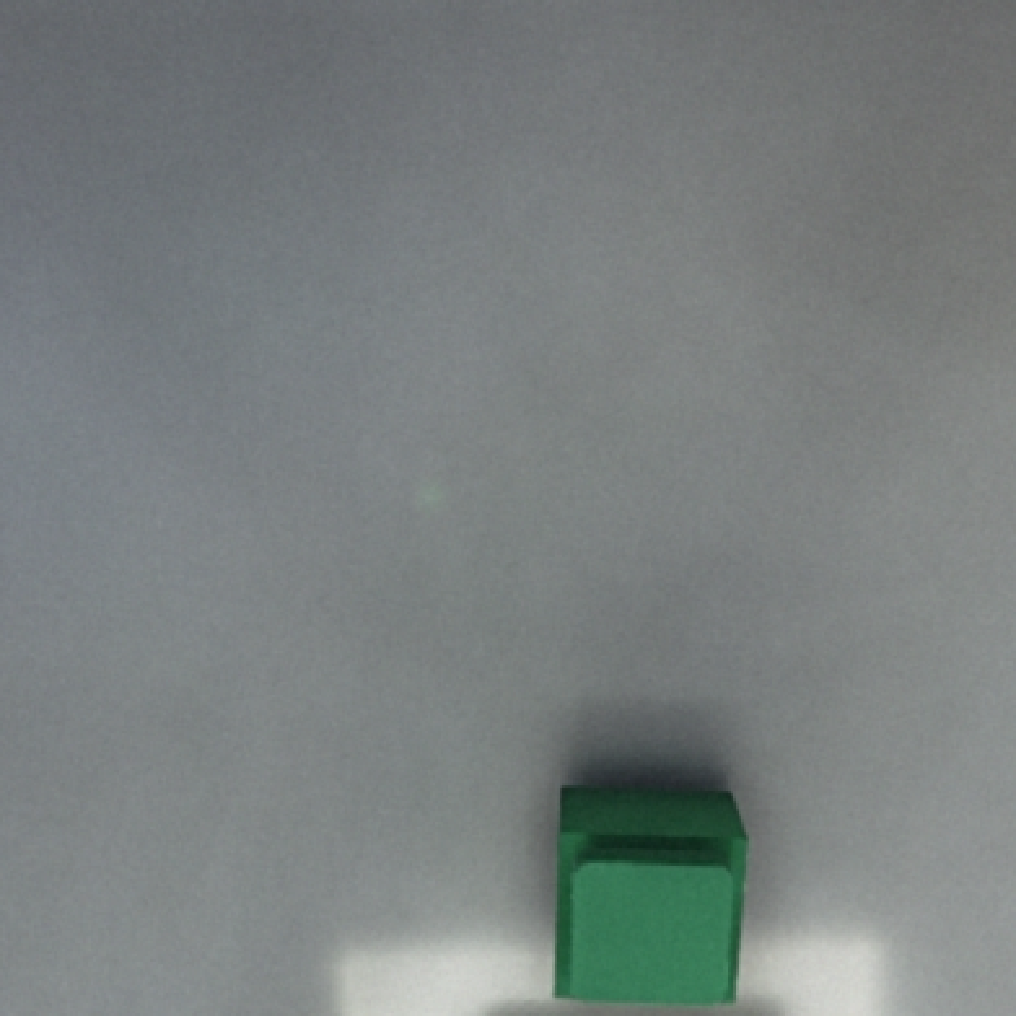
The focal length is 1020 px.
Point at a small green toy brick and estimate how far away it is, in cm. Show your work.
Position in the image: (654, 864)
Edge pixels: (647, 1005), (655, 788)
Apparent span = sqrt((655 - 647)^2 + (1005 - 788)^2) = 217 px
Physical span ≈ 3.7 cm
Distance = focal length * physical span / apparent span = 1020 * 3.7 / 217 = 17.4 cm
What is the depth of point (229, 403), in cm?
17.1
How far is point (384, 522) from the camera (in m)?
0.18
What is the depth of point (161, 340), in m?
0.17
